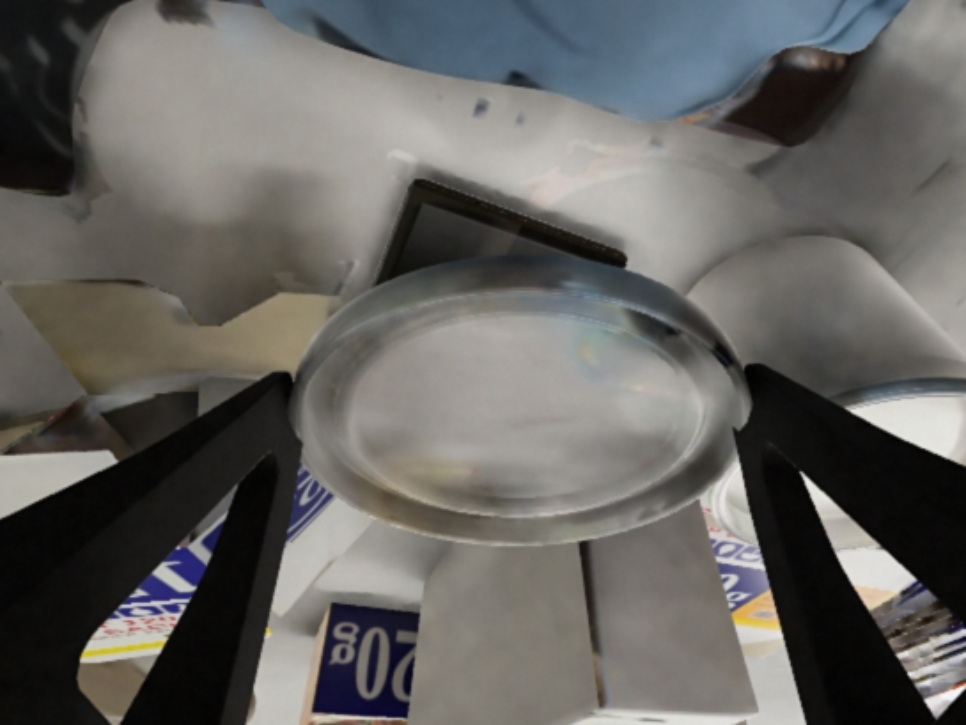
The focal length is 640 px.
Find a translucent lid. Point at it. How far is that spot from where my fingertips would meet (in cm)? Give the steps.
Where the fingertips would meet: pixel (518, 393), depth ~ 11.9 cm
Translucent lid: pixel (617, 444), depth ~ 13.1 cm
Ahead = object depth - fingertip depth = 13.1 - 11.9 = 1.2 cm
Right of the fingertips ~ 2.0 cm
Down from the fingertips ~ 1.1 cm
Straight-line distance = sqrt(ahead**2 + right**2 + down**2) = sqrt(1.2**2 + 2.0**2 + 1.1**2) = 2.6 cm
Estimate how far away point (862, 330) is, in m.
0.177
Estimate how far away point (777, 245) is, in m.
0.211
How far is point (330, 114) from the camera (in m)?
0.181
